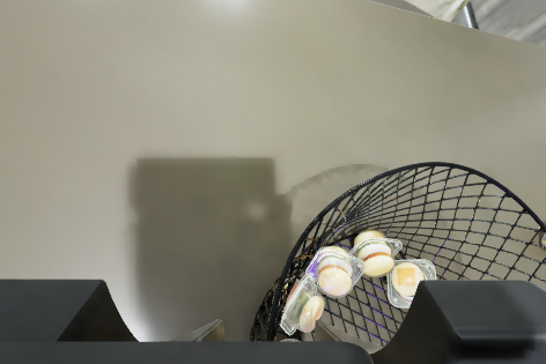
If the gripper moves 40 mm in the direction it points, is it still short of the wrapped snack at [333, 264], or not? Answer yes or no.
Yes.
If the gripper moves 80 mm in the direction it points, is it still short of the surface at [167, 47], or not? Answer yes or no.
Yes.
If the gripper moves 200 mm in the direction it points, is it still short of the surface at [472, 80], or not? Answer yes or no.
Yes.
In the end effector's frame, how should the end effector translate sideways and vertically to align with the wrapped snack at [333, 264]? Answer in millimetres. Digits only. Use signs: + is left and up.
[-43, -25]
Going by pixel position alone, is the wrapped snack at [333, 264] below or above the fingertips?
Above.
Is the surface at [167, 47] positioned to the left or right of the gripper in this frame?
left
